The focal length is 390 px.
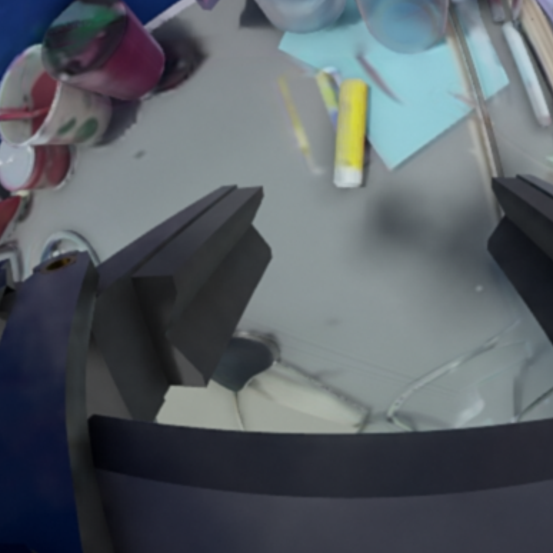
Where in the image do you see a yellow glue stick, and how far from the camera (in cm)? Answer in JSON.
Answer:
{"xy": [345, 137], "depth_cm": 23.9}

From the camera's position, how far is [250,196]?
9.4 centimetres

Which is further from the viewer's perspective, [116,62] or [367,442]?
[116,62]

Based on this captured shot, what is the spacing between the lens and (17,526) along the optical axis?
0.047ft

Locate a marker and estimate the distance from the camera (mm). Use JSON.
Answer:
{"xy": [519, 57], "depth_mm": 207}

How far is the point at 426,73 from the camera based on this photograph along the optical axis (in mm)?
233

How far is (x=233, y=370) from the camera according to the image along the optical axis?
287mm

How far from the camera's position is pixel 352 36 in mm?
239

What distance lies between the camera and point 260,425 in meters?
0.31

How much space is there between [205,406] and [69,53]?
0.28 meters

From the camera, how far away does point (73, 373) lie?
29mm

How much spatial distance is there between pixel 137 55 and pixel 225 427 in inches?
11.52

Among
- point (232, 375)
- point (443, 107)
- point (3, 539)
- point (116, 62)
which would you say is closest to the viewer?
point (3, 539)

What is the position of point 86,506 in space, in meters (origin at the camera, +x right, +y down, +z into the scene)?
(-0.011, 0.012, 0.017)

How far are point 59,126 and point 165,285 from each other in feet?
0.81

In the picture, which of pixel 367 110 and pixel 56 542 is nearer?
pixel 56 542

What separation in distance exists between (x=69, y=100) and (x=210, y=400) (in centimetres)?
25.3

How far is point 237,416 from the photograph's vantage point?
1.006ft

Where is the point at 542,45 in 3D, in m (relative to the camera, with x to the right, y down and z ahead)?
(0.187, -0.175, 0.205)
